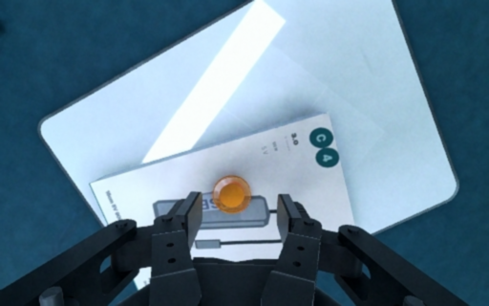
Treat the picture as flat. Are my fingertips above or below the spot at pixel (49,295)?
above

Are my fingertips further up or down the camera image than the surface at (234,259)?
up

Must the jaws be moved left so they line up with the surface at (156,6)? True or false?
true

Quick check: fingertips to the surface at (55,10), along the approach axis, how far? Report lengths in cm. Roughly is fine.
6 cm

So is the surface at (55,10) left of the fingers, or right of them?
left

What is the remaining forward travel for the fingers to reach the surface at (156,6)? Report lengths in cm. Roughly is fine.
6 cm

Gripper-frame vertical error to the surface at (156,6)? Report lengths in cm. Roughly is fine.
14 cm up

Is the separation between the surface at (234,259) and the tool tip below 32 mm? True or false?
false

